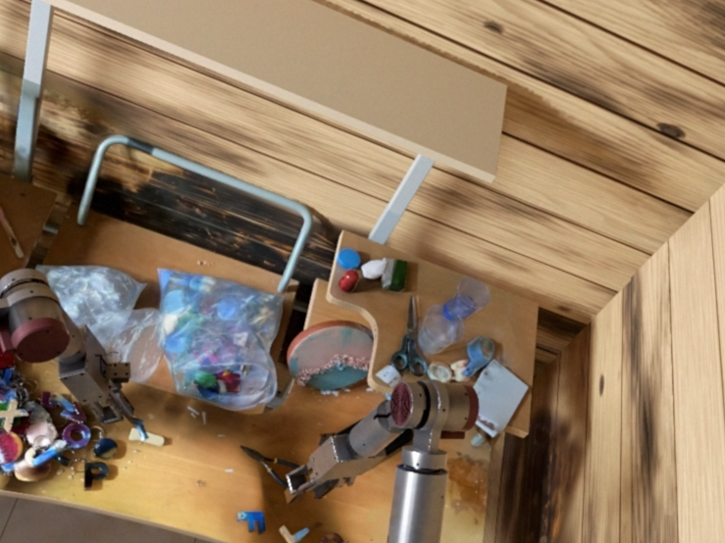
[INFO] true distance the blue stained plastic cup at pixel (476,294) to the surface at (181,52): 0.72 m
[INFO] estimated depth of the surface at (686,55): 1.48 m
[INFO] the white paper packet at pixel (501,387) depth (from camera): 1.73 m
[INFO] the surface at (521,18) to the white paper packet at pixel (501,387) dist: 0.65 m
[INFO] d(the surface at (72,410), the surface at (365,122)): 0.68 m
